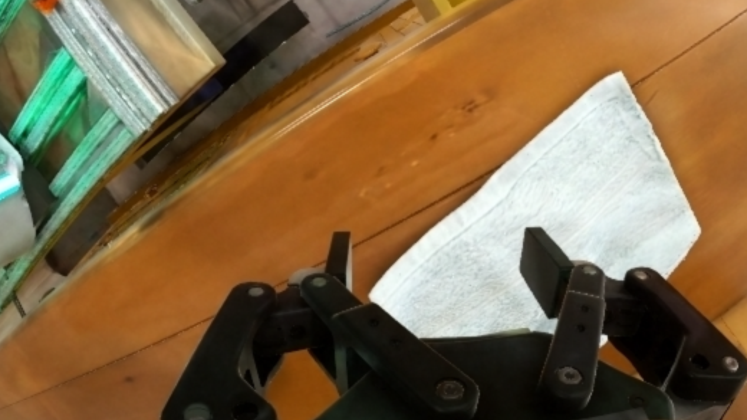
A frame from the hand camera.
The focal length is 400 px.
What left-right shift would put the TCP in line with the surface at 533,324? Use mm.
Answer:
About 95 millimetres to the right.
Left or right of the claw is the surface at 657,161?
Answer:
Going by the photo, right.
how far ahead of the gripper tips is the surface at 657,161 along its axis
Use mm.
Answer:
55 millimetres or so.
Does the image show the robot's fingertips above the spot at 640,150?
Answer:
No.
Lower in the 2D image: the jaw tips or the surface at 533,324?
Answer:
The surface at 533,324 is lower in the 2D image.
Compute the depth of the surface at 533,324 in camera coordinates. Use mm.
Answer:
Roughly 265 millimetres.
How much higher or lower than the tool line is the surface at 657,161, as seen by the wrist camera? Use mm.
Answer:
It's 25 millimetres up.
